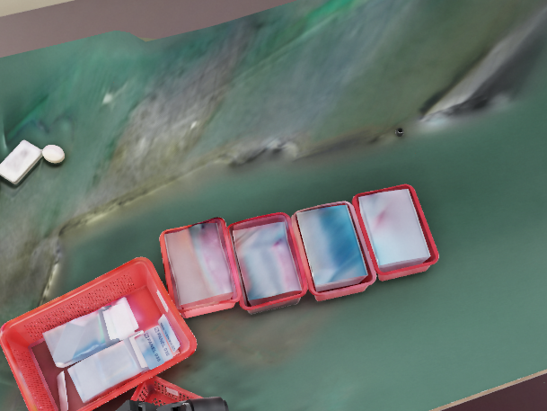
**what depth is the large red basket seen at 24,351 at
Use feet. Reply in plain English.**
The large red basket seen at 24,351 is at a depth of 5.0 feet.

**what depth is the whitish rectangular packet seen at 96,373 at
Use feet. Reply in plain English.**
The whitish rectangular packet seen at 96,373 is at a depth of 4.9 feet.

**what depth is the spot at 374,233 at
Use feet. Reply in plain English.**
The spot at 374,233 is at a depth of 5.3 feet.

